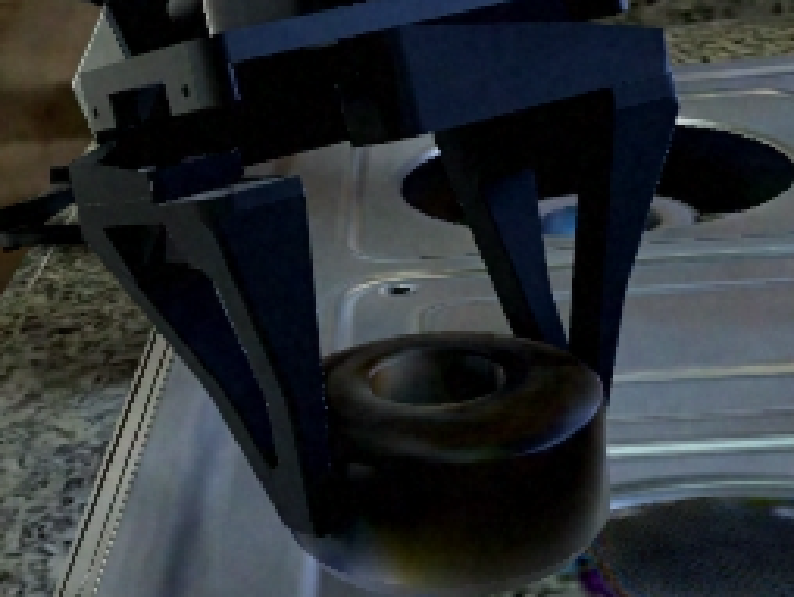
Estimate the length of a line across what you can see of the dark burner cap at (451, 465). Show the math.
Actual size ≈ 5.8 cm
Endpoints: (331, 465), (609, 465)
Size in the image = 609 − 331 = 278 px
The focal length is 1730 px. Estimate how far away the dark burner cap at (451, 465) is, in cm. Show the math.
Depth = focal length × actual size ÷ size in the image = 1730 × 5.8 ÷ 278 = 36.1 cm
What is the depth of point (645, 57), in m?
0.359
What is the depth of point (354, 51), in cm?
33.9
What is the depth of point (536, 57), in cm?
35.0
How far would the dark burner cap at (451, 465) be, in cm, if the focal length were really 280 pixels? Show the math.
Depth = focal length × actual size ÷ size in the image = 280 × 5.8 ÷ 278 = 5.8 cm
